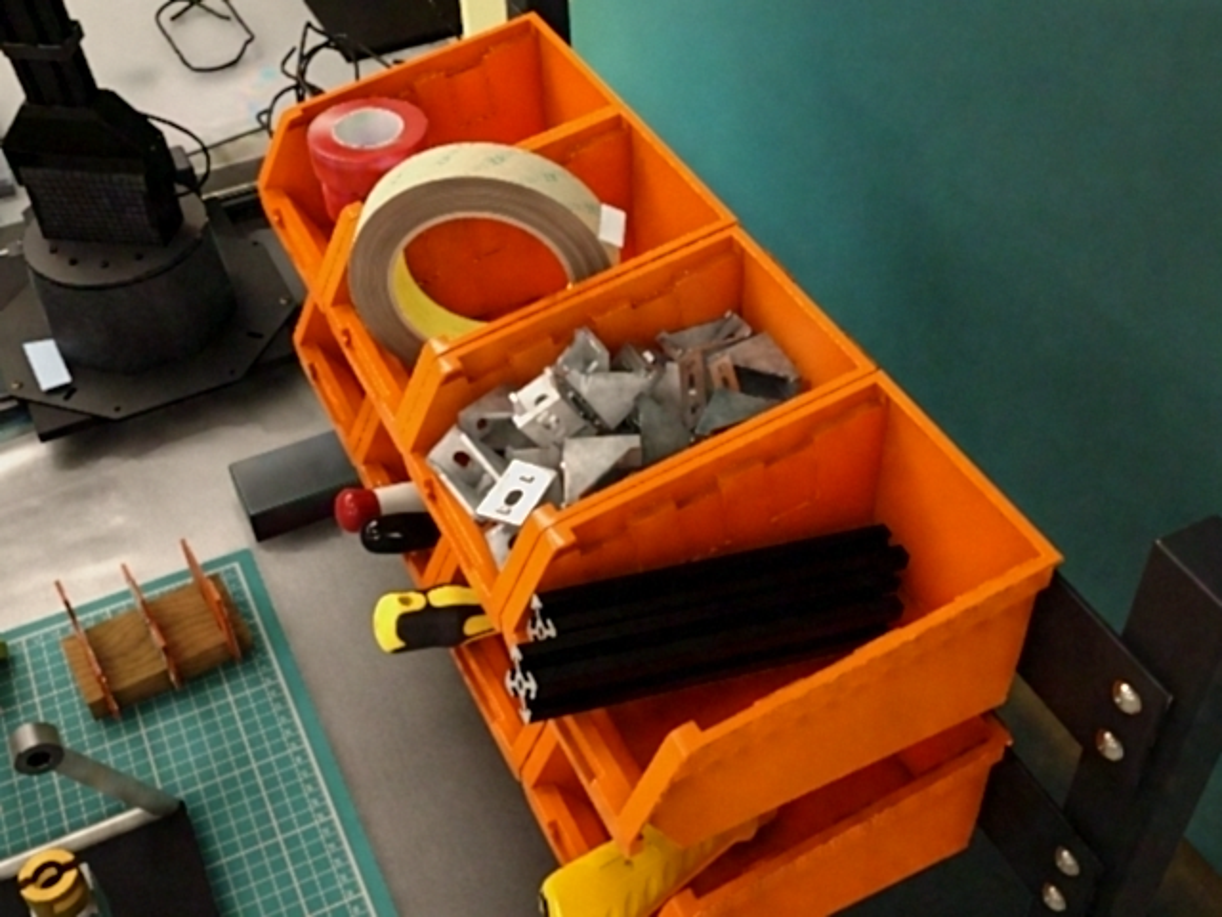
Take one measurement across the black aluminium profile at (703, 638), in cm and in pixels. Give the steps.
True size: about 2.7 cm
Edges: (697, 607), (712, 681)
Size in pixels = sqrt((712 - 697)^2 + (681 - 607)^2) = 76 px
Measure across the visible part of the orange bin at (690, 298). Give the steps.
True size: about 17.3 cm
Edges: (433, 519), (788, 273)
Size in pixels = sqrt((788 - 433)^2 + (519 - 273)^2) = 432 px
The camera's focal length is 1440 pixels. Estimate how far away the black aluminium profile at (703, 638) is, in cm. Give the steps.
Depth = focal length * true size / size in pixels = 1440 * 2.7 / 76 = 51.2 cm
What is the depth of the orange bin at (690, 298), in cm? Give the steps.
Depth = focal length * true size / size in pixels = 1440 * 17.3 / 432 = 57.7 cm
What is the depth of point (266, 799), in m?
0.771
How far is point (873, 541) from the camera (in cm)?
56.3
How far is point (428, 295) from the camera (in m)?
0.677
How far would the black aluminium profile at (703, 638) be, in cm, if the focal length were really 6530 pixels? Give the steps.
Depth = focal length * true size / size in pixels = 6530 * 2.7 / 76 = 232.0 cm
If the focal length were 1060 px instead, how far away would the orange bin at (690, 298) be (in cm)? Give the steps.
Depth = focal length * true size / size in pixels = 1060 * 17.3 / 432 = 42.4 cm
